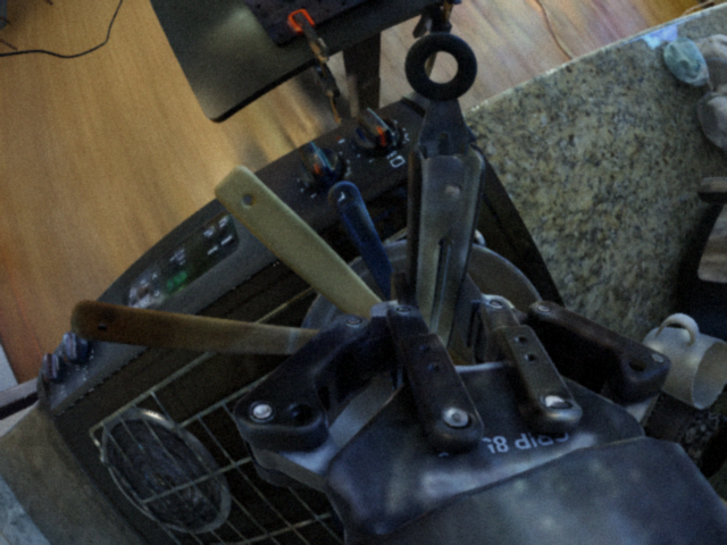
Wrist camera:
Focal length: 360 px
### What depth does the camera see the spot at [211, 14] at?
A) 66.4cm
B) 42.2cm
B)

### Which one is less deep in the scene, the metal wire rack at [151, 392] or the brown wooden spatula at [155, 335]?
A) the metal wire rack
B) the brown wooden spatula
B)

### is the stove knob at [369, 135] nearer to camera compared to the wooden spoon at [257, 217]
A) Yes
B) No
B)

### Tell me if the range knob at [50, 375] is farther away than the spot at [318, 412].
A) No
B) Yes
B)

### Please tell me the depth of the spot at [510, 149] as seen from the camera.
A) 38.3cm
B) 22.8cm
A)

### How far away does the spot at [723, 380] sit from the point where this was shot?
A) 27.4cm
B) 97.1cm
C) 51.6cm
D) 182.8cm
A)

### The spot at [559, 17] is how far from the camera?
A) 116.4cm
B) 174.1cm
A)

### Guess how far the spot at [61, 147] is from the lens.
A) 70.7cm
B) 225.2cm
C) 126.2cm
C)

